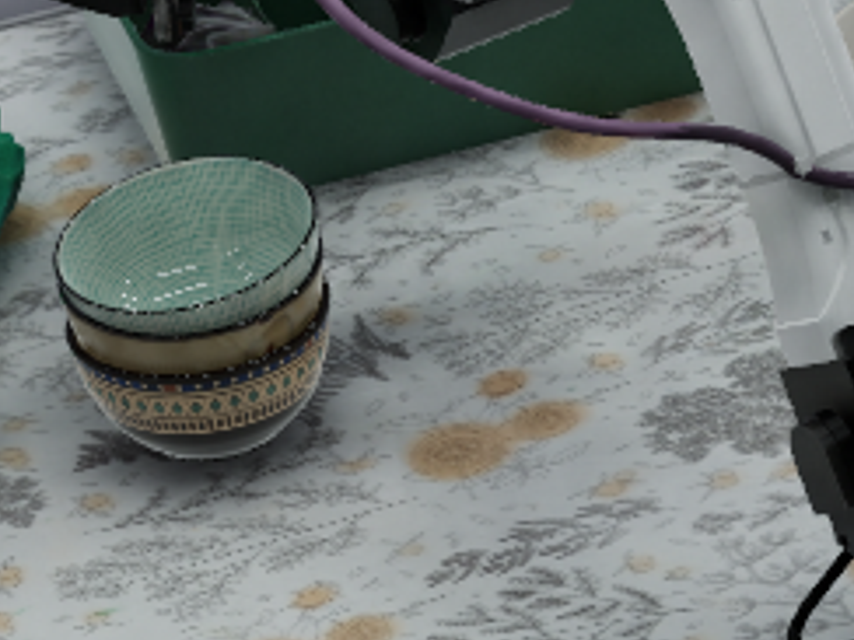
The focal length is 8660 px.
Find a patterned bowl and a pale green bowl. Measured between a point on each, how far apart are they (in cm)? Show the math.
Patterned bowl: pixel (138, 407), depth ~ 363.6 cm
Pale green bowl: pixel (134, 246), depth ~ 369.6 cm
Gap across the image ~ 6.7 cm
Depth gap = 369.6 - 363.6 = 6.0 cm
Total distance = sqrt(gap across the image**2 + depth gap**2) = sqrt(6.7**2 + 6.0**2) = 9.0 cm
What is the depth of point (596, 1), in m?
3.867
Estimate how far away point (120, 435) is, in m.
3.704
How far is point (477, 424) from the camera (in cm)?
368.2
